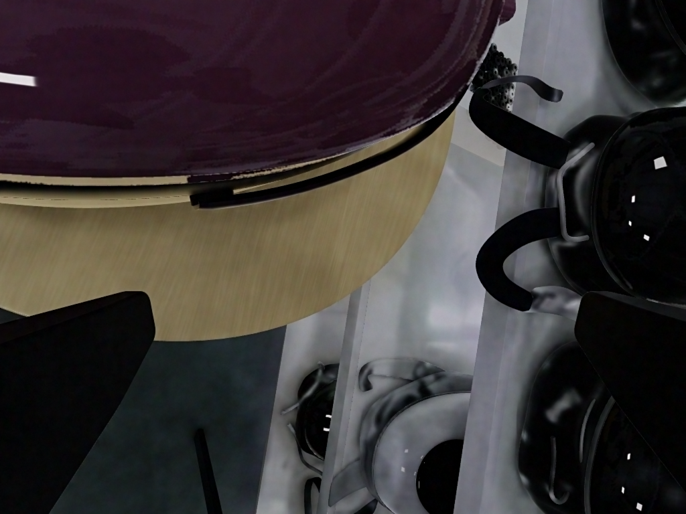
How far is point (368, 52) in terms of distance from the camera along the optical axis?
0.117 metres

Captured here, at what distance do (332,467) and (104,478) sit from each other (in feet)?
1.927

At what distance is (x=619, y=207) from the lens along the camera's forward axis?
0.488m

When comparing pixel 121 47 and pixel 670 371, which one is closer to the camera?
pixel 670 371

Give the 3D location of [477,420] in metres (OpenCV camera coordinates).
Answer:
(0.212, 0.259, 0.561)

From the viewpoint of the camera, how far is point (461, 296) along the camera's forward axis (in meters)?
1.065

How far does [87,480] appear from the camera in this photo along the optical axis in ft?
2.911

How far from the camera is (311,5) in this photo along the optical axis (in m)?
0.103

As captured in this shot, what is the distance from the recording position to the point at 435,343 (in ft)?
3.340

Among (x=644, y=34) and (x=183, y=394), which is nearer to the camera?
(x=644, y=34)

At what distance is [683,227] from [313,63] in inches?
22.88

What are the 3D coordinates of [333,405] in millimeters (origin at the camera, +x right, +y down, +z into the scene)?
(-23, 374, 895)

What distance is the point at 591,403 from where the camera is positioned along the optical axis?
19.50 inches

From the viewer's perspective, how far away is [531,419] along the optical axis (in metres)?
0.540

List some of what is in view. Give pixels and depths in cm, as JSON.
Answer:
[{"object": "black rounded container", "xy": [599, 181], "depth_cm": 50.7}]

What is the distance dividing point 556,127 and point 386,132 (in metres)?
0.575

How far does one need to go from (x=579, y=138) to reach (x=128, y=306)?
647mm

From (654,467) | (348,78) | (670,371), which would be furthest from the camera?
(654,467)
